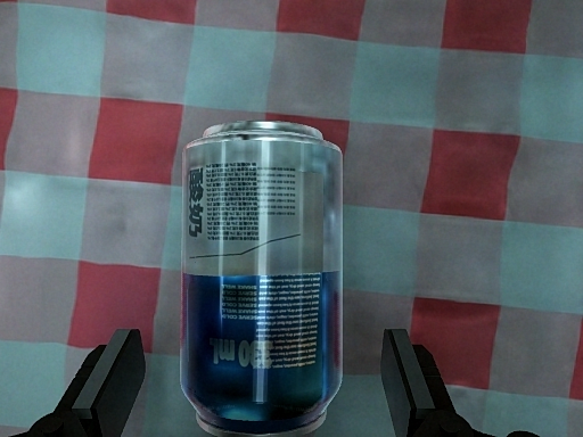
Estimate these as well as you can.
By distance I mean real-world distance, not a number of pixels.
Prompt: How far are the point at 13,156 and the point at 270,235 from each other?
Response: 14.5 centimetres

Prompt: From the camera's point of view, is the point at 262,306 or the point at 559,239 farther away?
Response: the point at 559,239

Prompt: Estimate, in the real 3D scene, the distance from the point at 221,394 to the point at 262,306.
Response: 3.3 centimetres

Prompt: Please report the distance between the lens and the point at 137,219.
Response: 21.8 centimetres

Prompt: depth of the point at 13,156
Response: 21.6 centimetres

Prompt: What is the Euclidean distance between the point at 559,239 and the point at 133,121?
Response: 21.3 centimetres

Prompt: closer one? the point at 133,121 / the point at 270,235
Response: the point at 270,235

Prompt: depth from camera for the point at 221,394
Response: 15.4 centimetres

